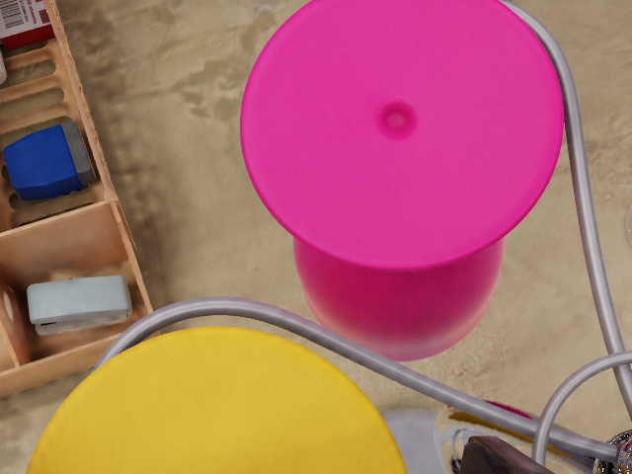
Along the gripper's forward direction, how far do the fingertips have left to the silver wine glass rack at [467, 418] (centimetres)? 6.0
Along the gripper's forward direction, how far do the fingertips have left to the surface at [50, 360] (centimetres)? 22.1
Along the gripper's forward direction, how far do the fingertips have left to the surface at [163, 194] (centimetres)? 35.2
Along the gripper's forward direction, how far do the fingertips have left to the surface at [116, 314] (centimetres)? 25.9
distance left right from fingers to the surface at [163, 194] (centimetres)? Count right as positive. -5.1
